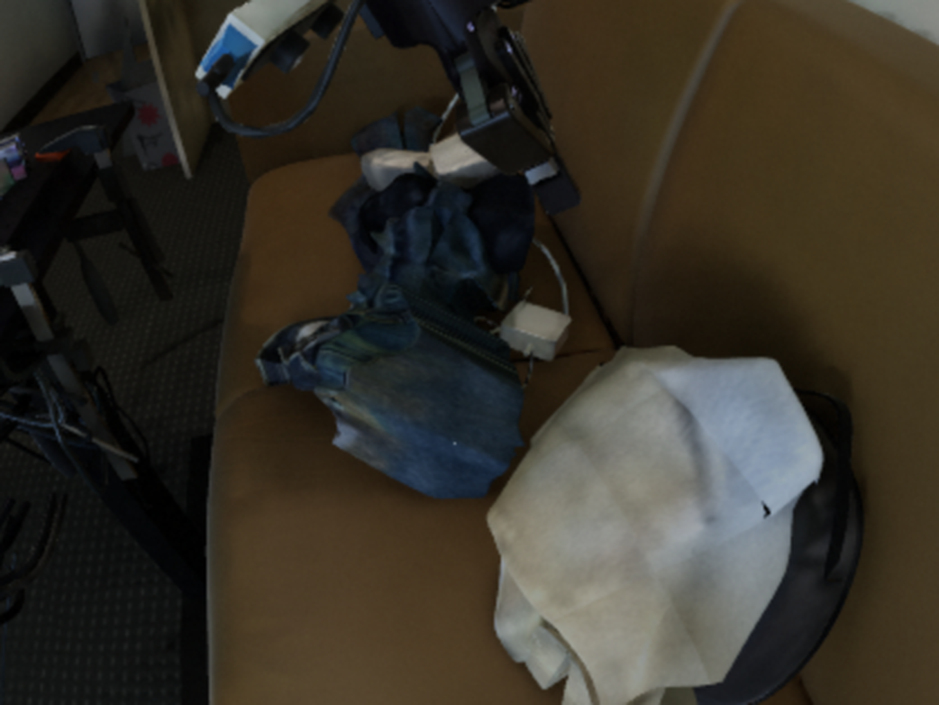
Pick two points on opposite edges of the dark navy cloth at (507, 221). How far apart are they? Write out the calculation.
True span ≈ 11.8 cm
Edges: (491, 177), (523, 266)
Span in the image = √((523 - 491)² + (266 - 177)²) = 95 px
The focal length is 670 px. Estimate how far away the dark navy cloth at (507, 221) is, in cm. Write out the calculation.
Distance = focal length × true span / span in the image = 670 × 11.8 / 95 = 83.2 cm
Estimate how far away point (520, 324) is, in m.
0.806
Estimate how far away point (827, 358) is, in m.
0.447
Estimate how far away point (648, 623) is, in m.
0.315
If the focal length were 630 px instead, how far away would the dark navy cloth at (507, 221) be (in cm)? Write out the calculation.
Distance = focal length × true span / span in the image = 630 × 11.8 / 95 = 78.3 cm
